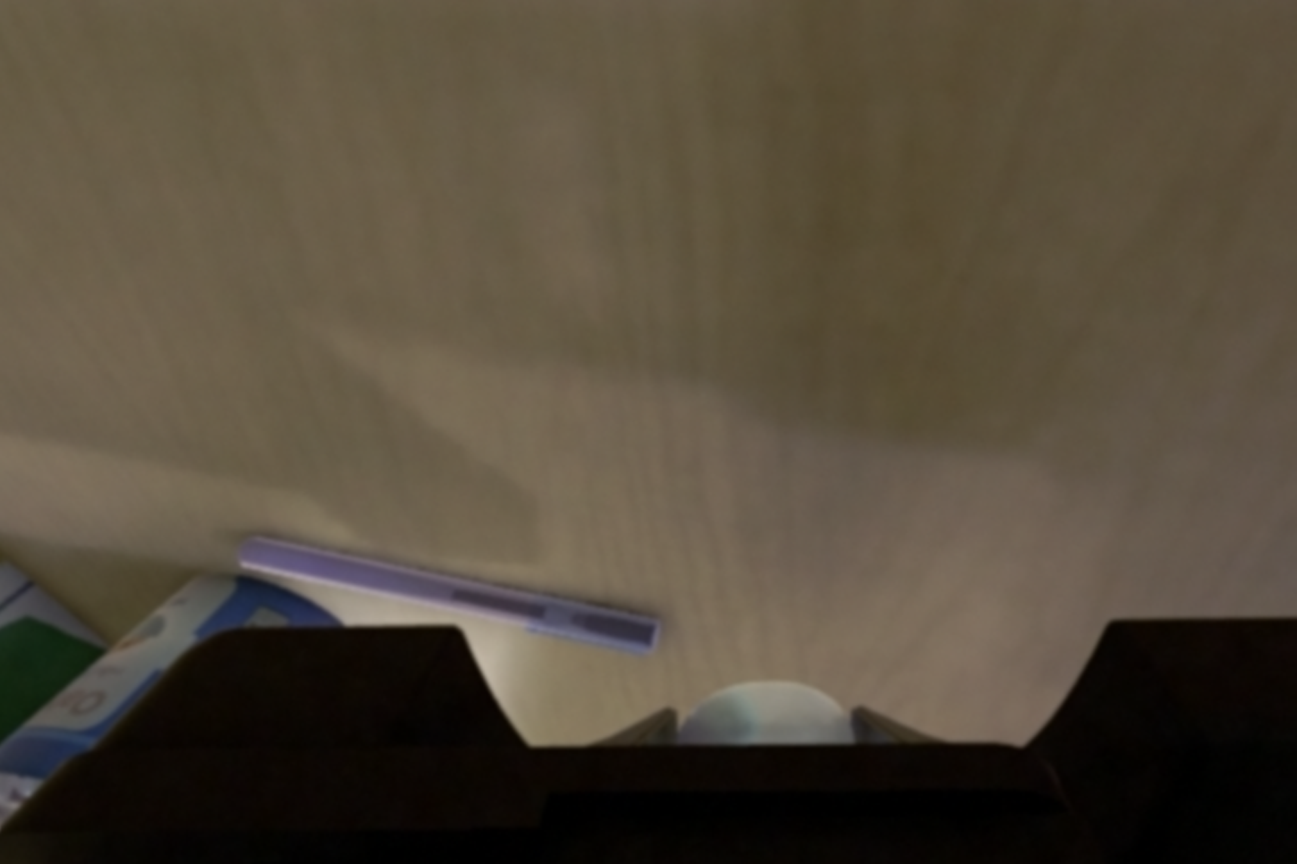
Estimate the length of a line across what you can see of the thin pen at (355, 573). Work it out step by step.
Real size ≈ 9.8 cm
Edges: (238, 549), (528, 609)
Apparent size = √((528 − 238)² + (609 − 549)²) = 296 px
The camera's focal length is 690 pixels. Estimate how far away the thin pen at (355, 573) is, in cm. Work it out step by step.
Depth = focal length × real size ÷ apparent size = 690 × 9.8 ÷ 296 = 22.8 cm
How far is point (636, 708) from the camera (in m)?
0.269
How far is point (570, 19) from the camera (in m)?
0.118
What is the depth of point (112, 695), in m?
0.209
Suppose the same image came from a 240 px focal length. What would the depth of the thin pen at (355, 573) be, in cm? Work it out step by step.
Depth = focal length × real size ÷ apparent size = 240 × 9.8 ÷ 296 = 7.9 cm
